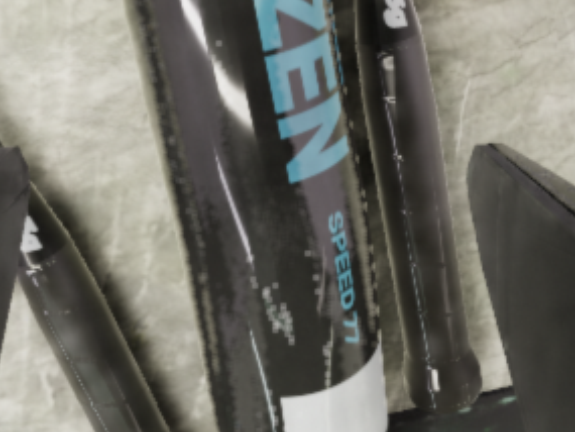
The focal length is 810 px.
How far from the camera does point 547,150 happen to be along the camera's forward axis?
0.330 metres

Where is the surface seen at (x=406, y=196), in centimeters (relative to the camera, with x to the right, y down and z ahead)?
(4.4, -0.8, 30.2)

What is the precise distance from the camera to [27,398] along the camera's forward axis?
352 mm

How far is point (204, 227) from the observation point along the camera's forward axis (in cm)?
25.7

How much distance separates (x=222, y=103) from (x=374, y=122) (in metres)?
0.079

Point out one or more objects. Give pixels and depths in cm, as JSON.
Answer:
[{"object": "badminton racket", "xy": [51, 283], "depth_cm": 30.1}, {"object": "black shuttlecock tube", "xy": [249, 229], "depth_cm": 25.0}]

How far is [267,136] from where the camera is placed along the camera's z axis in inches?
9.28

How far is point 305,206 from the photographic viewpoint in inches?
9.77

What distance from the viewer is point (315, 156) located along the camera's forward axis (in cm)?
24.4

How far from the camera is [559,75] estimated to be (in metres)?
0.316

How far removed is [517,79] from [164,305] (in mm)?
169

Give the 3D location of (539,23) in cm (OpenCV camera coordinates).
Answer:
(9.6, -7.4, 30.5)

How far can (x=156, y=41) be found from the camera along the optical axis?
0.231 metres

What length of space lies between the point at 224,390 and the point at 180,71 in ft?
0.389
